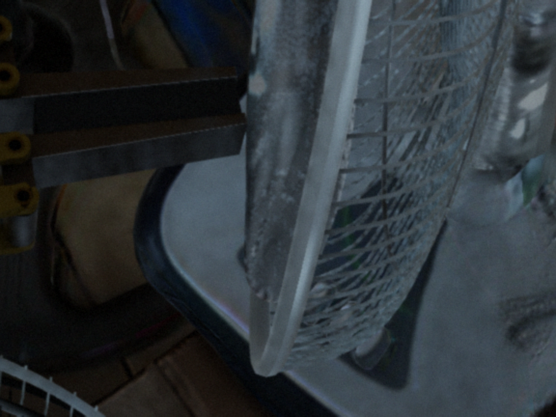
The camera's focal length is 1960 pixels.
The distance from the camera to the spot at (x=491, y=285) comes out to 42 inches.
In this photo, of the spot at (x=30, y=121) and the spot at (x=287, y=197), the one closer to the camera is the spot at (x=30, y=121).
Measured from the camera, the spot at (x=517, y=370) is 42 inches away.
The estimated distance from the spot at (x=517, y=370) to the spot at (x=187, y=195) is 8 inches.
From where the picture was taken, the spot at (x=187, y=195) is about 44 inches away.
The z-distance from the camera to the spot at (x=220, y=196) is 44 inches.
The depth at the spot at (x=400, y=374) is 42 inches.
